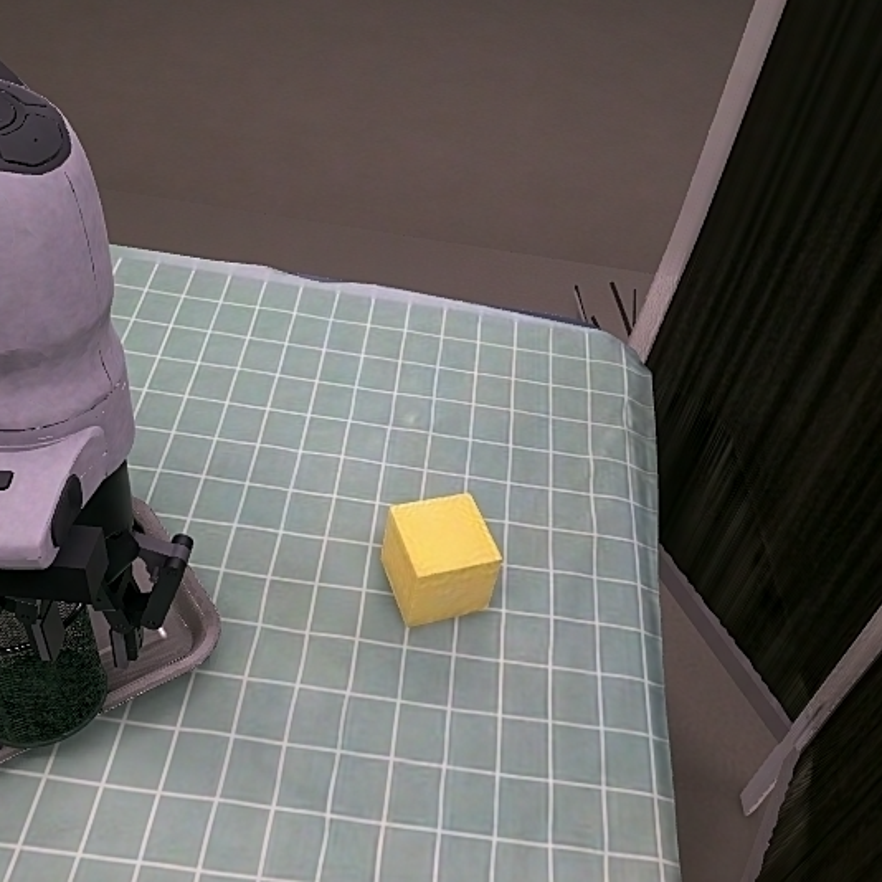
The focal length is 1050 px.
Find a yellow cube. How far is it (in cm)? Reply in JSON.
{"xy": [417, 560], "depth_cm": 80.2}
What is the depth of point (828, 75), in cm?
115.4
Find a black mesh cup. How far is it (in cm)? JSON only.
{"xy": [48, 720], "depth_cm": 72.0}
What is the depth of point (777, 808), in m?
1.333
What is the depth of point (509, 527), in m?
0.928
